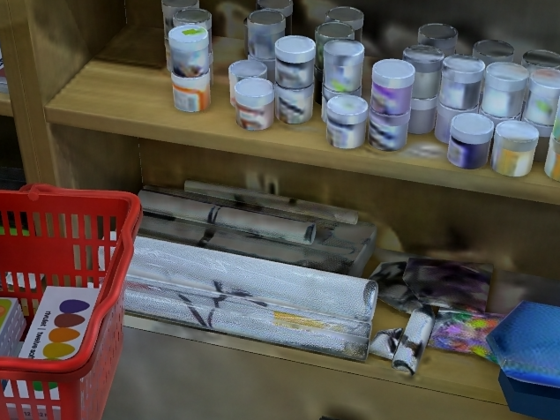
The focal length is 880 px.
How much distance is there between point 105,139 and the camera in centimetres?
143.6

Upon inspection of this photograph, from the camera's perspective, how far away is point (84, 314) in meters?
1.144

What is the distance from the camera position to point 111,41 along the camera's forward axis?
1386mm

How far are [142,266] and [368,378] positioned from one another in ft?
1.311

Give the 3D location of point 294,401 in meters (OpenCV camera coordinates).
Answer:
(0.023, 0.313, 1.428)

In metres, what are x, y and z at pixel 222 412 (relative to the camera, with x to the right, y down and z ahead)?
(-0.098, 0.344, 1.493)

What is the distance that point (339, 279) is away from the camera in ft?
4.447

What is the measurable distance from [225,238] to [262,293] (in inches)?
5.50

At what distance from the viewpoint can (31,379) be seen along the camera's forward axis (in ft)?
2.986

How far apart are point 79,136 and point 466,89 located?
596 millimetres

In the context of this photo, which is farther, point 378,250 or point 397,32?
point 378,250

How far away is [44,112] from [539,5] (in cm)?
71.2

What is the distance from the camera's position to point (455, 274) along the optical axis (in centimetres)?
144.7

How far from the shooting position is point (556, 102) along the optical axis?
1.064 m

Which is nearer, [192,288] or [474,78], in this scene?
[474,78]

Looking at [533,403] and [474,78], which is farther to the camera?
[533,403]

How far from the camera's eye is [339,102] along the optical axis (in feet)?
3.701
